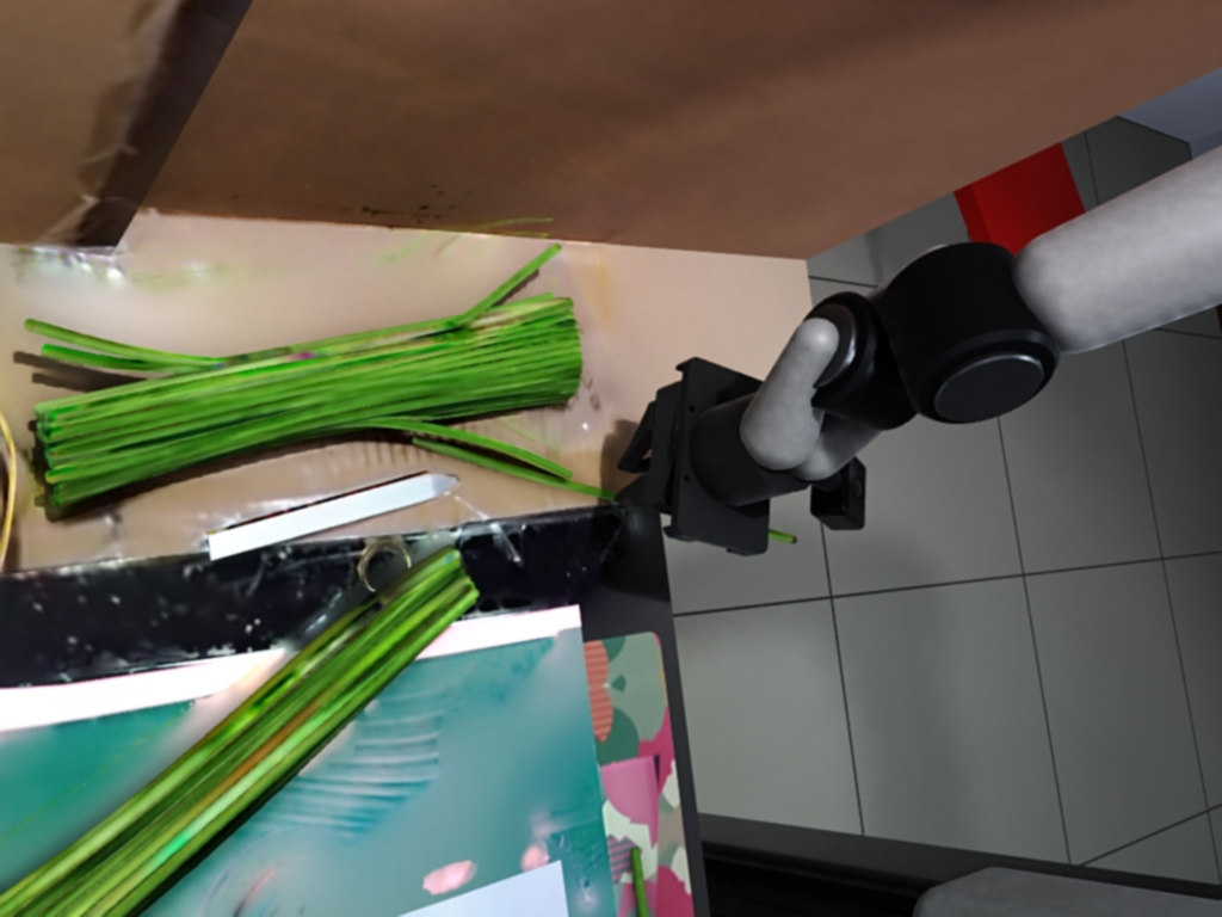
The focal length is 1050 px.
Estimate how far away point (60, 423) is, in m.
0.454
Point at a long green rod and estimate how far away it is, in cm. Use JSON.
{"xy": [606, 493], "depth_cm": 67.4}
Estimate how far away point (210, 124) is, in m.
0.467
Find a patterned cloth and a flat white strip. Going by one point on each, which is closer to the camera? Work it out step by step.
Patterned cloth: pixel (629, 789), depth ≈ 65.5 cm
Flat white strip: pixel (349, 510), depth ≈ 57.3 cm
Compare the depths: 57.3 < 65.5
Closer to the camera: flat white strip
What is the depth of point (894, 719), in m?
1.901
